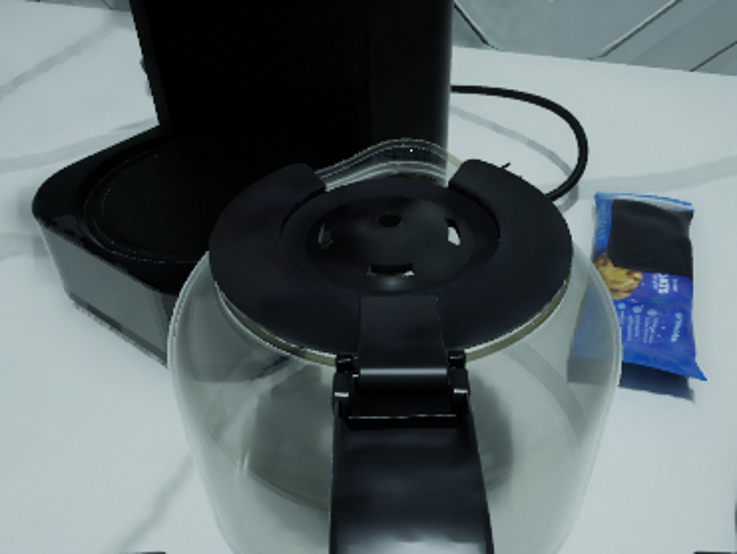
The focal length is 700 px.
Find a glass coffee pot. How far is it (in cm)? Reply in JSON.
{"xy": [375, 371], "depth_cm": 13.4}
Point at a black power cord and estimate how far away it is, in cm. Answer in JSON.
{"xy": [502, 90], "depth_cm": 41.9}
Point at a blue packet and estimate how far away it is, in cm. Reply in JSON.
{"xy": [642, 293], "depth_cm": 29.6}
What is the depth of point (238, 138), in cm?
34.9
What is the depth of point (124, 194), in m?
0.309
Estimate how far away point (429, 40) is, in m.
0.272
